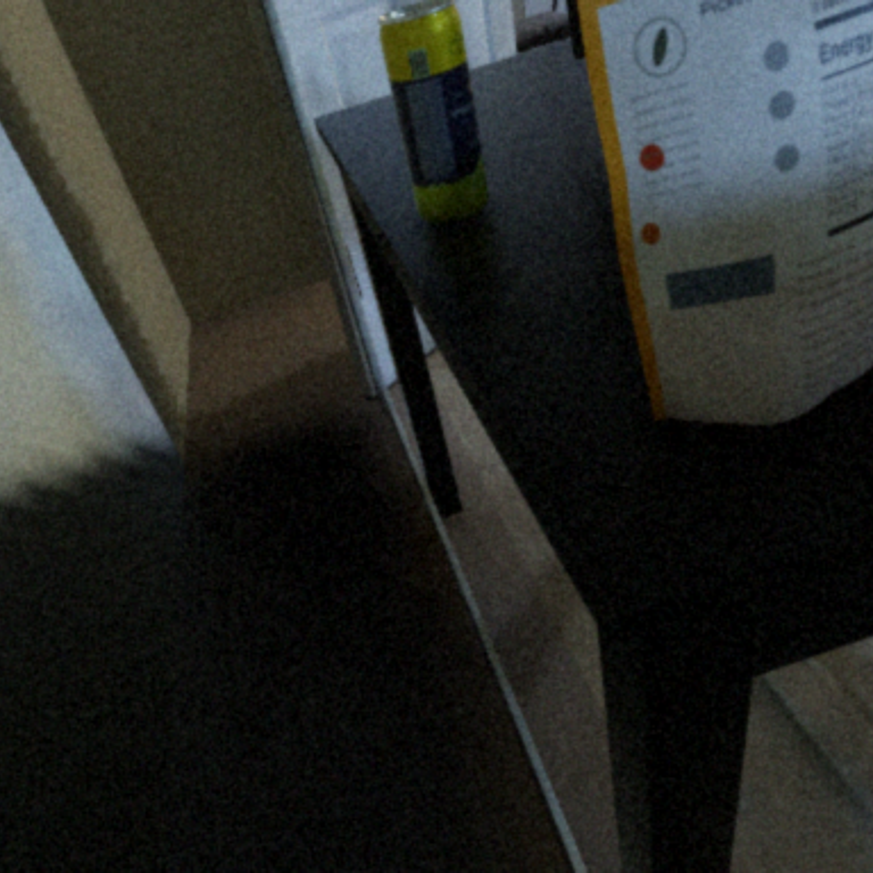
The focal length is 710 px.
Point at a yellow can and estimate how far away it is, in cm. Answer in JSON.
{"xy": [410, 60], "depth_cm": 47.9}
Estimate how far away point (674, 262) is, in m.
0.257
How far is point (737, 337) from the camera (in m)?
0.269
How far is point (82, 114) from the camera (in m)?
1.844
